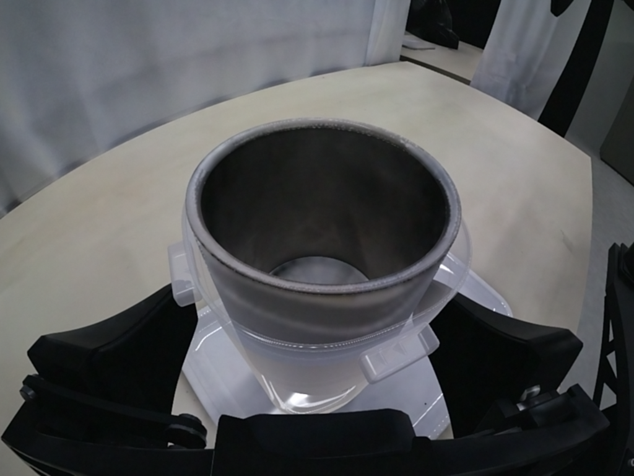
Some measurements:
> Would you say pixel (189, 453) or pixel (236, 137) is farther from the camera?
Pixel (236, 137).
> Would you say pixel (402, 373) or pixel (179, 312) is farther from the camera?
Pixel (402, 373).
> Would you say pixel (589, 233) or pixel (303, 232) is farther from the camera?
Pixel (589, 233).
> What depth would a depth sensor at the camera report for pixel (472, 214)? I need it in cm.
Around 34.1 cm.
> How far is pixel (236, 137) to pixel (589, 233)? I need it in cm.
Around 53.8 cm.
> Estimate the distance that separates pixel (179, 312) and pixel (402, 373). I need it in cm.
Around 17.9 cm.
